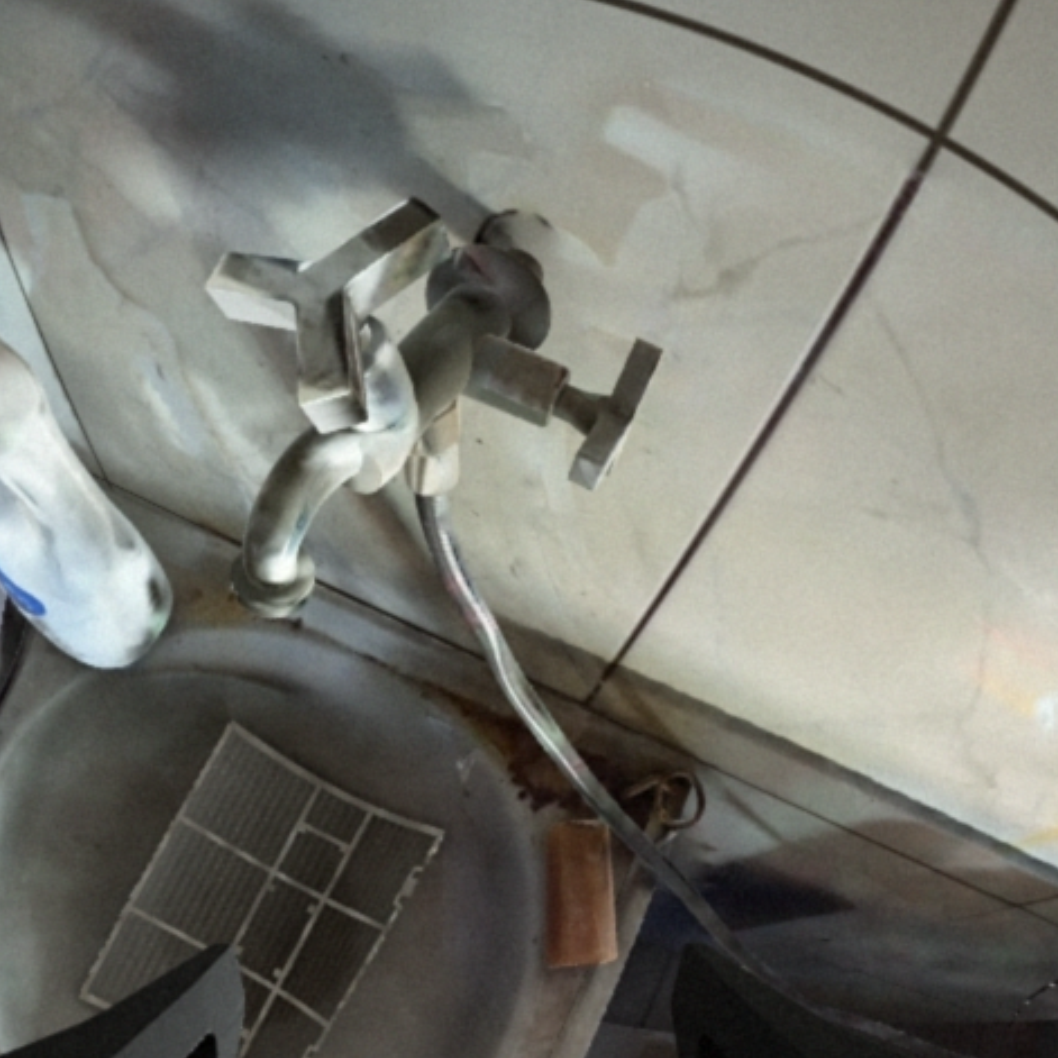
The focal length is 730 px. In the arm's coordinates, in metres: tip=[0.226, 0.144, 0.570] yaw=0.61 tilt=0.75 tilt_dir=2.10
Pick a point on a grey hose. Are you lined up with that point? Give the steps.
Grey hose: at (436, 513)
Where the gripper would land if lowered straight down: (411, 964)
Error right in the picture ≈ -0.004 m
Error up in the picture ≈ 0.183 m
Picture right, in the arm's axes = (cos(yaw), sin(yaw)) = (cos(0.61), sin(0.61)) = (0.820, 0.573)
Picture up, in the arm's axes = (-sin(yaw), cos(yaw)) = (-0.573, 0.820)
Move = error right · picture right + error up · picture up = -0.004 · (0.820, 0.573) + 0.183 · (-0.573, 0.820) = (-0.108, 0.148) m
Goal = tip + move = (0.226, 0.144) + (-0.108, 0.148) = (0.118, 0.292) m
Length of the move = √((-0.108)² + 0.148²) = 0.183 m
Lined up (within 0.02 m)? 0.183 ≥ 0.02, so no
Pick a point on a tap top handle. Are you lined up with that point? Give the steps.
Tap top handle: at (324, 365)
Where the gripper would land if lowered straight down: (411, 964)
Error right in the picture ≈ -0.031 m
Error up in the picture ≈ 0.113 m
Picture right, in the arm's axes = (cos(yaw), sin(yaw)) = (cos(0.61), sin(0.61)) = (0.820, 0.573)
Picture up, in the arm's axes = (-sin(yaw), cos(yaw)) = (-0.573, 0.820)
Move = error right · picture right + error up · picture up = -0.031 · (0.820, 0.573) + 0.113 · (-0.573, 0.820) = (-0.090, 0.075) m
Goal = tip + move = (0.226, 0.144) + (-0.090, 0.075) = (0.136, 0.219) m
Length of the move = √((-0.090)² + 0.075²) = 0.117 m
Lined up (within 0.02 m)? 0.117 ≥ 0.02, so no
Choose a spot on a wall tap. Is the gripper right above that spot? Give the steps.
Wall tap: at (421, 387)
Where the gripper would land if lowered straight down: (411, 964)
Error right in the picture ≈ -0.012 m
Error up in the picture ≈ 0.162 m
Picture right, in the arm's axes = (cos(yaw), sin(yaw)) = (cos(0.61), sin(0.61)) = (0.820, 0.573)
Picture up, in the arm's axes = (-sin(yaw), cos(yaw)) = (-0.573, 0.820)
Move = error right · picture right + error up · picture up = -0.012 · (0.820, 0.573) + 0.162 · (-0.573, 0.820) = (-0.103, 0.126) m
Goal = tip + move = (0.226, 0.144) + (-0.103, 0.126) = (0.123, 0.270) m
Length of the move = √((-0.103)² + 0.126²) = 0.163 m
Lined up (within 0.02 m)? 0.163 ≥ 0.02, so no
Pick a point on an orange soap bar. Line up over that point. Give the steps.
Orange soap bar: at (576, 919)
Where the gripper would land if lowered straight down: (411, 964)
Error right in the picture ≈ 0.106 m
Error up in the picture ≈ 0.032 m
Picture right, in the arm's axes = (cos(yaw), sin(yaw)) = (cos(0.61), sin(0.61)) = (0.820, 0.573)
Picture up, in the arm's axes = (-sin(yaw), cos(yaw)) = (-0.573, 0.820)
Move = error right · picture right + error up · picture up = 0.106 · (0.820, 0.573) + 0.032 · (-0.573, 0.820) = (0.069, 0.087) m
Goal = tip + move = (0.226, 0.144) + (0.069, 0.087) = (0.295, 0.231) m
Length of the move = √(0.069² + 0.087²) = 0.111 m
Lined up before the move (within 0.02 m)? 0.111 ≥ 0.02, so no
